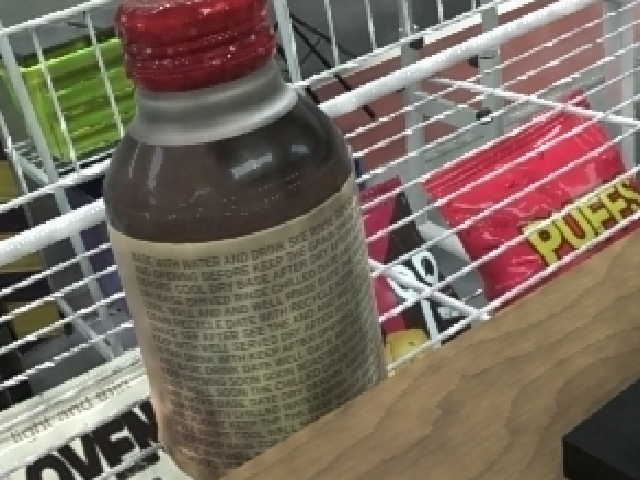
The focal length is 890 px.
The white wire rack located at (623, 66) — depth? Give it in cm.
63.7
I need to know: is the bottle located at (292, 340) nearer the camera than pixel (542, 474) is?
No
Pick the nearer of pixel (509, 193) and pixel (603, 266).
pixel (603, 266)
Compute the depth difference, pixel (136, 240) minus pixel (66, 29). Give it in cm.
-143.1
